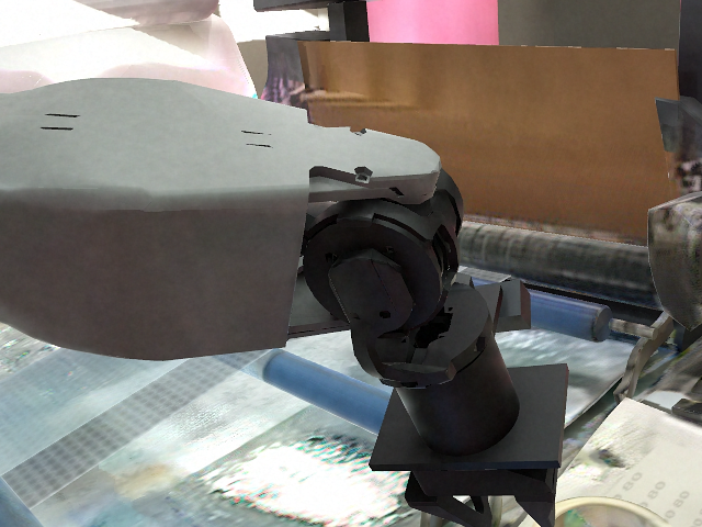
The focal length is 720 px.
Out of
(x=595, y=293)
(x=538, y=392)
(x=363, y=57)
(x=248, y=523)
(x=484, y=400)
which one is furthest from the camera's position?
(x=363, y=57)

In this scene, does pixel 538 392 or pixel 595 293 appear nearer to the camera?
pixel 538 392

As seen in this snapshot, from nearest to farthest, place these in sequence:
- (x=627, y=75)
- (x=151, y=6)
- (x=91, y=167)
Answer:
(x=91, y=167) → (x=627, y=75) → (x=151, y=6)

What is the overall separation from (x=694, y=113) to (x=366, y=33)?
699mm

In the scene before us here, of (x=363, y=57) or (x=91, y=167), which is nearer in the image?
(x=91, y=167)

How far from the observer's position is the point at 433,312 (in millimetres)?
312

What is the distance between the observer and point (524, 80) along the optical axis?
3.404ft

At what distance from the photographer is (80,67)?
153.6 cm

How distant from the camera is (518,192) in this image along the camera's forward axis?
43.60 inches

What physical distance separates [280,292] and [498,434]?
0.469 ft

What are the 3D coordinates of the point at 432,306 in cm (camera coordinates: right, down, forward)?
(3.5, 1.8, 30.6)

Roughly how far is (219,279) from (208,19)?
1566 mm

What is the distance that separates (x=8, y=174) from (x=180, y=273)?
69mm

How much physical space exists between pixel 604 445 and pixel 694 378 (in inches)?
7.30

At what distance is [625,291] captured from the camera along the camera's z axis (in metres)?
0.826

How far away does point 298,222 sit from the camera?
27.4 centimetres

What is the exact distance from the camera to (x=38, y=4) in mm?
1441

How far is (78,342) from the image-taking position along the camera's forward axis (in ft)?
0.978

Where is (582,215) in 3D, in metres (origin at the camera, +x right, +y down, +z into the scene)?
(0.336, -0.069, 1.036)

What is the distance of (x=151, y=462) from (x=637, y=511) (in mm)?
443

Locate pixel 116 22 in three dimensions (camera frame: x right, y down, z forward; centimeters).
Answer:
(-50.1, -51.5, 154.5)

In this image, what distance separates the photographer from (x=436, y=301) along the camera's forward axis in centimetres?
30.4

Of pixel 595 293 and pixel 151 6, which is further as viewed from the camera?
pixel 151 6
